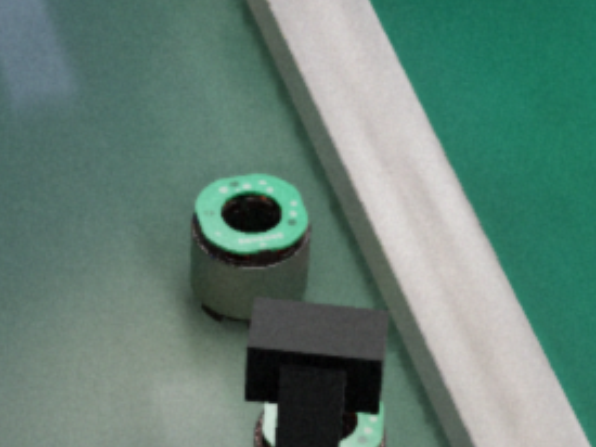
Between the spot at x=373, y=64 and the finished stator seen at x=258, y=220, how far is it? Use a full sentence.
Measured in 3D, the distance from the finished stator seen at x=258, y=220 to the spot at x=373, y=64 is 0.11 m.
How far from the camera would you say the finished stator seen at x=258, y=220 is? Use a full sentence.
Relative to the camera, the finished stator seen at x=258, y=220 sits at a depth of 1.44 m.
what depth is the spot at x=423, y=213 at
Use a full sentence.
Looking through the camera, the spot at x=423, y=213 is about 1.45 m away.
